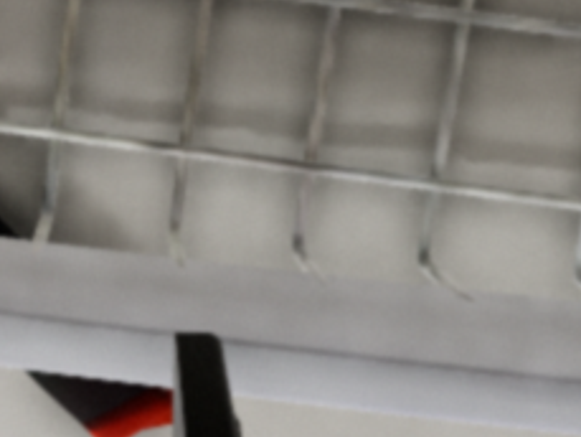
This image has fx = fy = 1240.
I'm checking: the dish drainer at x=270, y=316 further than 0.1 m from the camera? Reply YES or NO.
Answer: YES
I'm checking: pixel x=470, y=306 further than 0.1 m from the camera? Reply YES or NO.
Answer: YES
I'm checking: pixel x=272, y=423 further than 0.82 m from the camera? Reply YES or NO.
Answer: NO
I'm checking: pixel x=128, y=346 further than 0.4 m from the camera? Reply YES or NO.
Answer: NO
